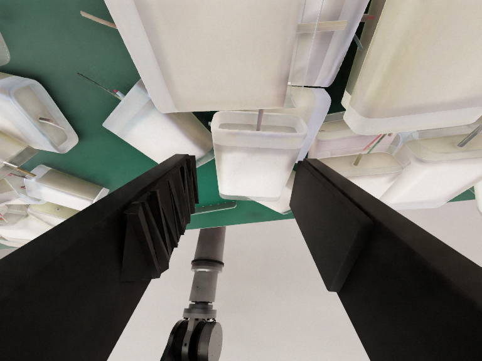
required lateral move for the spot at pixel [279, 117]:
right
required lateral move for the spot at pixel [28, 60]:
left
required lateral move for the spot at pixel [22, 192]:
left
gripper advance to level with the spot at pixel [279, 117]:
0.6 centimeters
